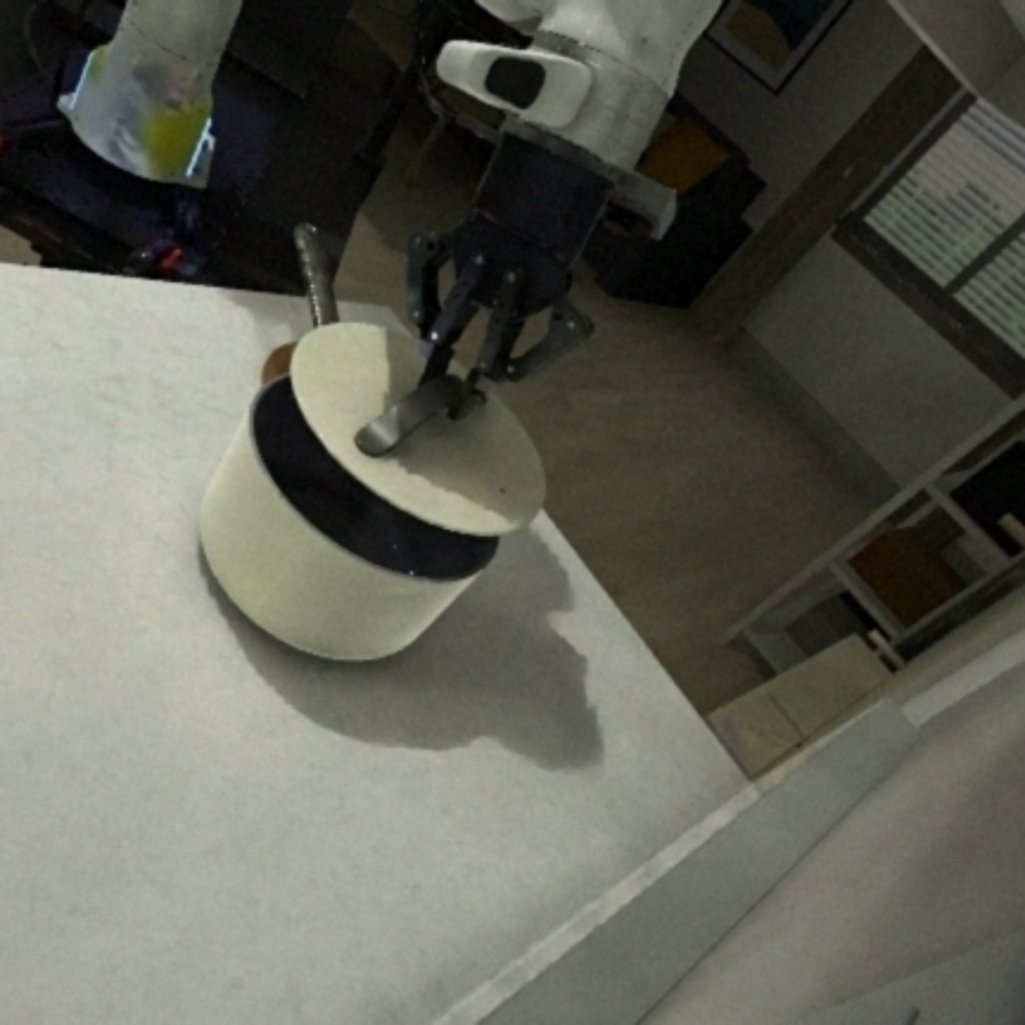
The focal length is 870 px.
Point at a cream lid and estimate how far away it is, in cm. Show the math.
Position in the image: (330, 387)
Edges: (301, 341), (535, 517)
Size in the image = sqrt((535 - 301)^2 + (517 - 341)^2) = 293 px
Actual size ≈ 19.8 cm
Depth = focal length * actual size / size in the image = 870 * 19.8 / 293 = 58.8 cm
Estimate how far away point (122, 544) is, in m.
0.58
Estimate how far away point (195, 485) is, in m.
0.66
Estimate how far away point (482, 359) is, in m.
0.56
